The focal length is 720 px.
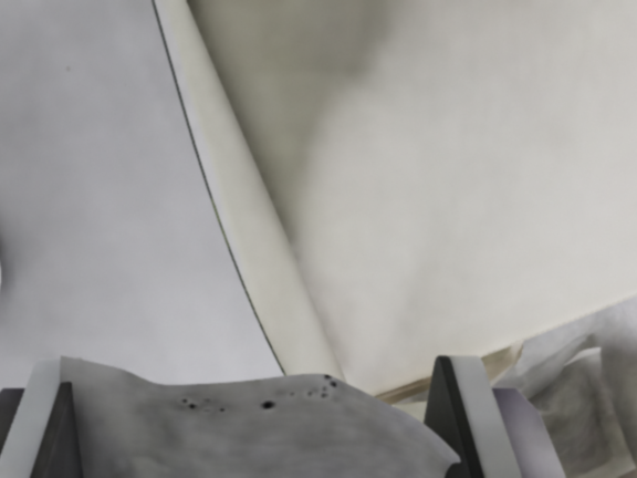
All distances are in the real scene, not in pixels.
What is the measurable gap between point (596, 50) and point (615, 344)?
143 millimetres

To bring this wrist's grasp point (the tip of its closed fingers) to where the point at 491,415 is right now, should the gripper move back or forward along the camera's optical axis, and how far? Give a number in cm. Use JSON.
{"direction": "back", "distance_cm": 1.8}

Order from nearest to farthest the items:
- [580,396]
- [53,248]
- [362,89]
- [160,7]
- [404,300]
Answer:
[160,7]
[362,89]
[404,300]
[580,396]
[53,248]

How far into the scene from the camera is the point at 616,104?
0.534ft

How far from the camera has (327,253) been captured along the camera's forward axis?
0.547 feet

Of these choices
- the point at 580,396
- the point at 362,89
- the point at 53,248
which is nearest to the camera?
the point at 362,89

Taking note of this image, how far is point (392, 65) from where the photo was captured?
14.6cm

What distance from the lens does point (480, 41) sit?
0.484ft

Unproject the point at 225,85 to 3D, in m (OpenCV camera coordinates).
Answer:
(-0.018, -0.030, 0.139)

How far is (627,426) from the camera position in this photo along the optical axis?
11.02 inches

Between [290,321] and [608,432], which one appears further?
[608,432]

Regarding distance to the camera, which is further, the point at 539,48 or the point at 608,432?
the point at 608,432

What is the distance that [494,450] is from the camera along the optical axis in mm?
96

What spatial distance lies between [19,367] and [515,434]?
0.265 meters

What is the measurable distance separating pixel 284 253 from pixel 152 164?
0.503 ft

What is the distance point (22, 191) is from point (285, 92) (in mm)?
189

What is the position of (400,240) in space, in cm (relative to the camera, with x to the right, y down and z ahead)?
(1.9, 0.0, 16.9)

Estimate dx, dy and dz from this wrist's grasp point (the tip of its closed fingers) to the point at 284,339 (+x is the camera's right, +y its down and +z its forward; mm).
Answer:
(2, -1, 32)

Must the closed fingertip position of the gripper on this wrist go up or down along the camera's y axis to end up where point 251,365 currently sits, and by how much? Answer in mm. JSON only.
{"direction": "down", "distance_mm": 35}

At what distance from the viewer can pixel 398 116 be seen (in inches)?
5.98

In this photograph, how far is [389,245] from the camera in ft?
0.555

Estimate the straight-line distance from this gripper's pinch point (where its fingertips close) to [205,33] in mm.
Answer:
63

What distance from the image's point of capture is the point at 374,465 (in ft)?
0.363

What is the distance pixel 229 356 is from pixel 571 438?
143 millimetres

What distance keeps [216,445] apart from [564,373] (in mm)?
187

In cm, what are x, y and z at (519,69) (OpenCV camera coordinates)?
(4.2, -3.6, 15.3)

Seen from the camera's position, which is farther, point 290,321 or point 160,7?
point 290,321
